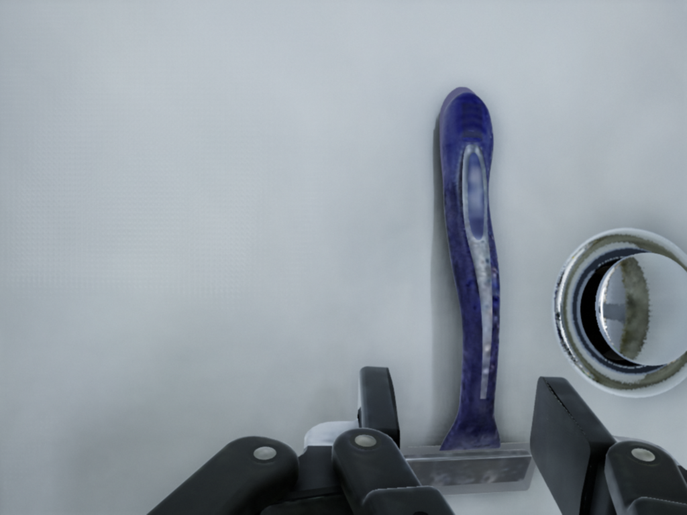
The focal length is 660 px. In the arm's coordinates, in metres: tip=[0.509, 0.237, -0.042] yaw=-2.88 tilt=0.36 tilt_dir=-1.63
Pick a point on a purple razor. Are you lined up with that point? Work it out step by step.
Purple razor: at (457, 470)
Going straight down, the gripper lands at: (421, 387)
Error right in the image ≈ 0.008 m
Error up in the image ≈ -0.023 m
Image right, in the arm's axes = (cos(yaw), sin(yaw)) = (cos(-2.88), sin(-2.88)) = (-0.966, -0.259)
Image up, in the arm's axes = (-sin(yaw), cos(yaw)) = (0.259, -0.966)
Move = error right · image right + error up · image up = 0.008 · (-0.966, -0.259) + (-0.023) · (0.259, -0.966) = (-0.014, 0.020) m
Target = tip + move = (0.509, 0.237) + (-0.014, 0.020) = (0.495, 0.257) m
Distance to move = √((-0.014)² + 0.020²) = 0.024 m
Lined up (within 0.02 m)? 0.024 ≥ 0.02, so no
